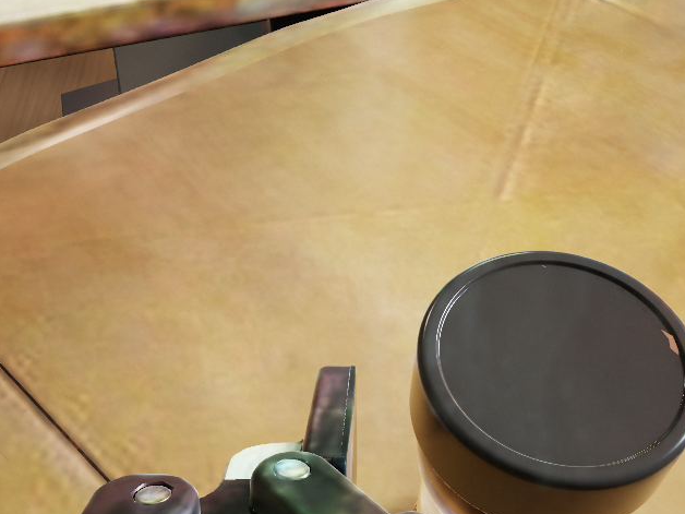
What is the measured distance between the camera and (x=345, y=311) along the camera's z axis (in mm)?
290

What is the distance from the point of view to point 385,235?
0.309 meters

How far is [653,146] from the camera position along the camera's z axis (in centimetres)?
33.0

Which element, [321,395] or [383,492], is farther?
[383,492]

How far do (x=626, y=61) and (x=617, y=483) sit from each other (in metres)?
0.276

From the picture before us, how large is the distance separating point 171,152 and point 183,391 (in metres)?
0.110

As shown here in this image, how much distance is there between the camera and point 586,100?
347mm

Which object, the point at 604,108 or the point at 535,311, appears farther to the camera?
the point at 604,108

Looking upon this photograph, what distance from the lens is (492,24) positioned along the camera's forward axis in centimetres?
37.9

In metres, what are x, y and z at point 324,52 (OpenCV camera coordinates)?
(-0.008, -0.092, 0.371)

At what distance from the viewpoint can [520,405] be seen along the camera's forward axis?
0.136 m

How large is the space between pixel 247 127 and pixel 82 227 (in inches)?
3.10

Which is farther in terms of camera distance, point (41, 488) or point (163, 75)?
point (163, 75)

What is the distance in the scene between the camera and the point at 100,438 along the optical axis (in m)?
0.265

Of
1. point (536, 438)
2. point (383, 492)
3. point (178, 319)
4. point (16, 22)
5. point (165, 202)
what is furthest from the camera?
point (16, 22)

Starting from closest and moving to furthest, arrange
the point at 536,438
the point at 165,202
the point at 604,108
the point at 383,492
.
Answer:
the point at 536,438
the point at 383,492
the point at 165,202
the point at 604,108

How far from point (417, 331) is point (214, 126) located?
12.9 cm

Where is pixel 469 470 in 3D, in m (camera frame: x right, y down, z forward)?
(0.021, 0.036, 0.136)

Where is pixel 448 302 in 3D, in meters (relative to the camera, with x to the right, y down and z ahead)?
(0.019, 0.008, 0.148)

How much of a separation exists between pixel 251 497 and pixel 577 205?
232mm

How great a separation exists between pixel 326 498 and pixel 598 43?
0.314 metres

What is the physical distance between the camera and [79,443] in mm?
264

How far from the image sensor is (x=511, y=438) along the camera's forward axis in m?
0.132
